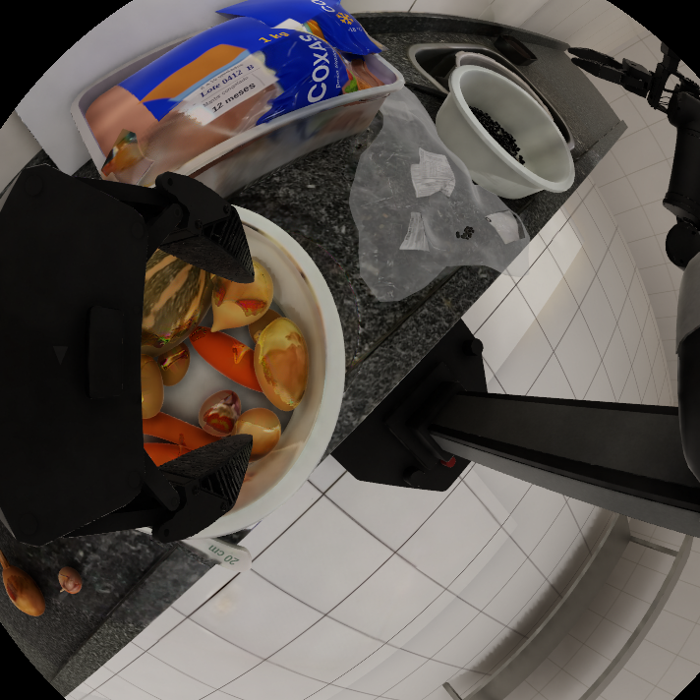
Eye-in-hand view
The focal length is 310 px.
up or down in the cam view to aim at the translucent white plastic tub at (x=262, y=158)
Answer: up
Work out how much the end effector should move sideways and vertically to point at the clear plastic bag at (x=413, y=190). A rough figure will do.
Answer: right 11 cm, then up 21 cm
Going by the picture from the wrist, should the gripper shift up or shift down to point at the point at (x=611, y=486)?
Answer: down
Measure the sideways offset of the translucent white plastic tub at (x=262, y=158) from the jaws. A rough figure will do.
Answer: left 4 cm
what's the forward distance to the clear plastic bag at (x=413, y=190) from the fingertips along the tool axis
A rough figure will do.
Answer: 14 cm
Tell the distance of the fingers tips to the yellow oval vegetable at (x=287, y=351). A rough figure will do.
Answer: 4 cm
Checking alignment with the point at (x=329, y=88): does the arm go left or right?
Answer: right
